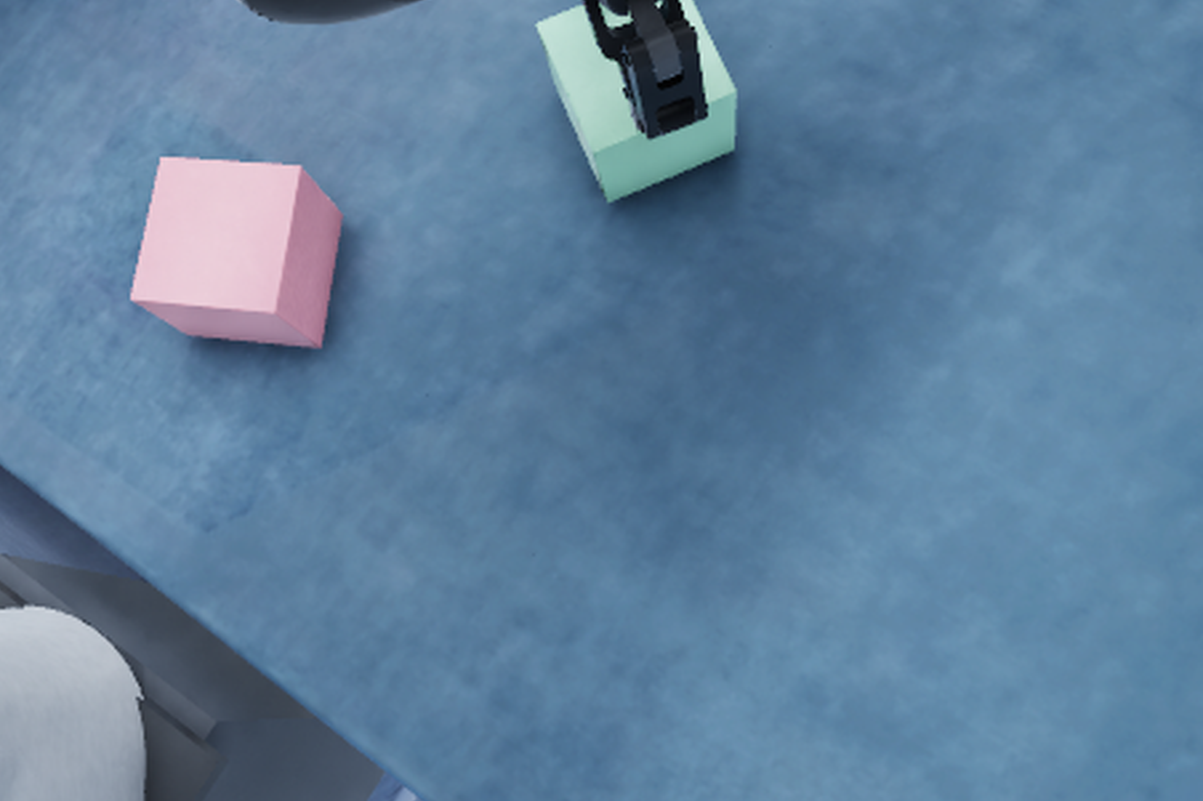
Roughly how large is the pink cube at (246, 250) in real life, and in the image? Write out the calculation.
Actual span ≈ 9.6 cm
Endpoints: (143, 233), (334, 265)
Span in the image = sqrt((334 - 143)^2 + (265 - 233)^2) = 194 px
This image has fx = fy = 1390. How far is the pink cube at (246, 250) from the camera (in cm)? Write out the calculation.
Depth = focal length * actual span / span in the image = 1390 * 9.6 / 194 = 68.8 cm
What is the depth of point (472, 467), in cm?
65.5
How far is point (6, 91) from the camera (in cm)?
76.4
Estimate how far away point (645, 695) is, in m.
0.61
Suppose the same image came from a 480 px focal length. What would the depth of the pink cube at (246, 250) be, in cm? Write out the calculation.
Depth = focal length * actual span / span in the image = 480 * 9.6 / 194 = 23.8 cm
